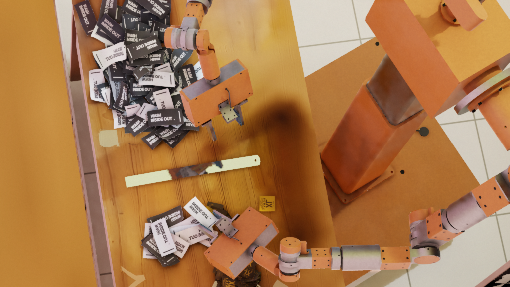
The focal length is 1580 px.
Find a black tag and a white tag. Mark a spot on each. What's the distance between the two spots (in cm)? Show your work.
Black tag: pixel (161, 119), depth ≈ 387.4 cm
White tag: pixel (201, 214), depth ≈ 376.7 cm
Difference in the image plane ≈ 24.9 cm
Depth difference = 387.4 - 376.7 = 10.7 cm
Distance = √(difference in the image plane² + depth difference²) = √(24.9² + 10.7²) = 27.1 cm
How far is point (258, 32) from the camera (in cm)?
399.0
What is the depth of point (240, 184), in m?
3.873
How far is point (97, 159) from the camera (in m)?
3.847
